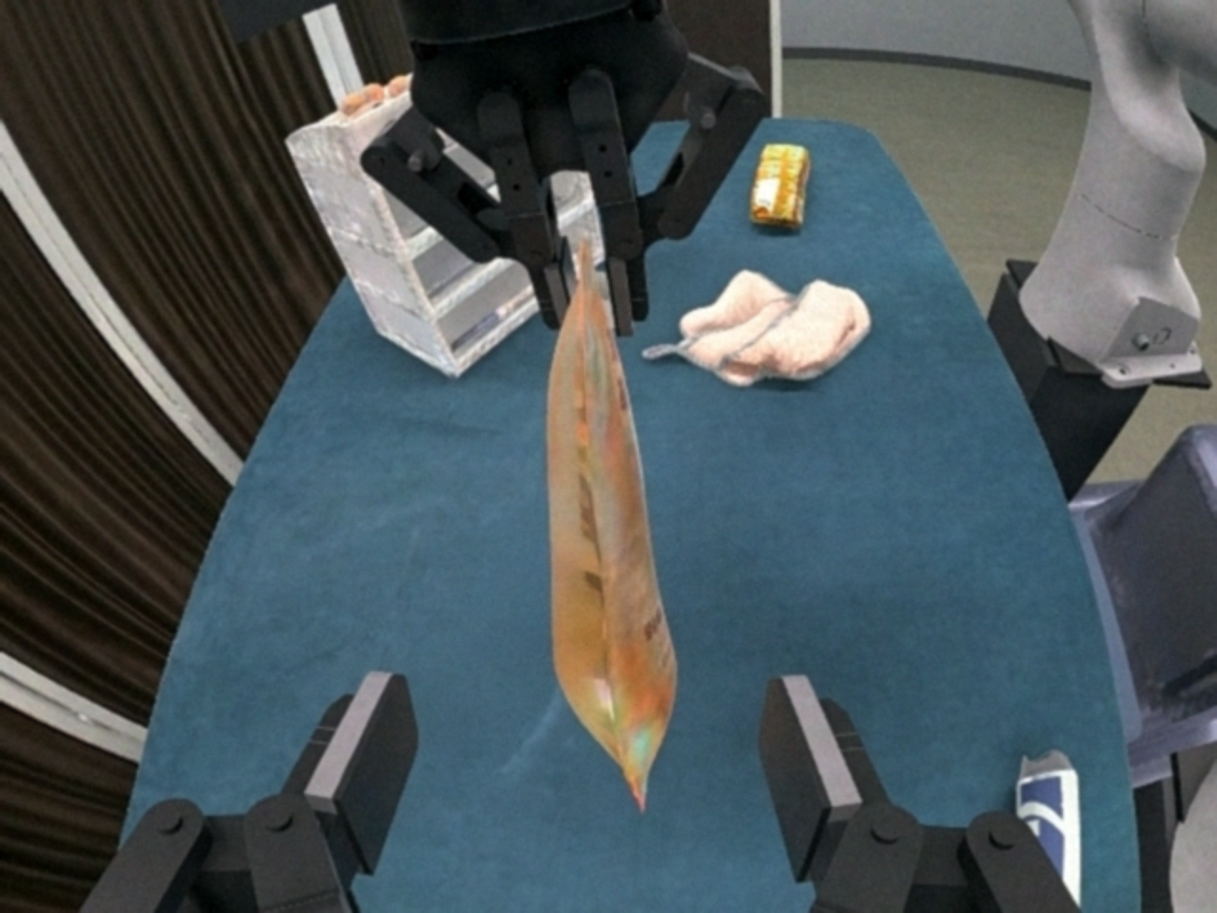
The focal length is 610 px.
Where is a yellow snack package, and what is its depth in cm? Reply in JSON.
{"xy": [788, 179], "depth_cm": 60.0}
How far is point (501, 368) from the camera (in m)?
0.528
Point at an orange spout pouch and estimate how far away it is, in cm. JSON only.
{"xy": [613, 670], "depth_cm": 17.0}
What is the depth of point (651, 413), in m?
0.471
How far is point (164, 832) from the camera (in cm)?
6.2
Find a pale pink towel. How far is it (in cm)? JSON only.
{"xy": [814, 331], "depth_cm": 46.4}
